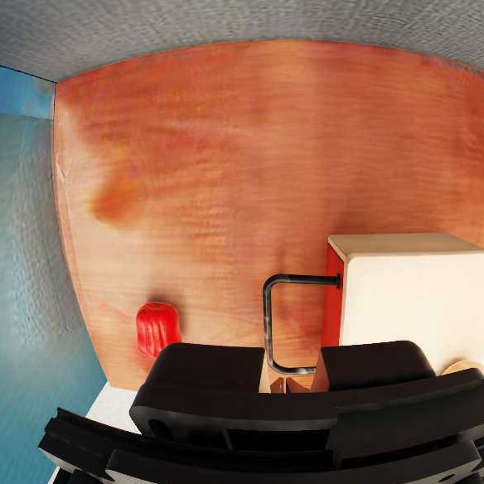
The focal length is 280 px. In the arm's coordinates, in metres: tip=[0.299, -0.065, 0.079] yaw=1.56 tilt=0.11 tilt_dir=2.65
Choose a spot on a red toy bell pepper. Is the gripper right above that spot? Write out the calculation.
Red toy bell pepper: pixel (157, 320)
Spot straight below the gripper: (276, 288)
Error right in the image ~ -0.114 m
Error up in the image ~ -0.017 m
Image right, in the arm's axes = (cos(yaw), sin(yaw)) = (cos(1.56), sin(1.56)) = (0.011, 1.000)
Image up, in the arm's axes = (-sin(yaw), cos(yaw)) = (-1.000, 0.011)
Move = error right * image right + error up * image up = -0.114 * (0.011, 1.000) + (-0.017) * (-1.000, 0.011) = (0.016, -0.114) m
Target = tip + move = (0.299, -0.065) + (0.016, -0.114) = (0.315, -0.179) m
Distance to move = sqrt(0.016**2 + (-0.114)**2) = 0.115 m
Lined up (within 0.02 m)? 0.115 >= 0.02, so no
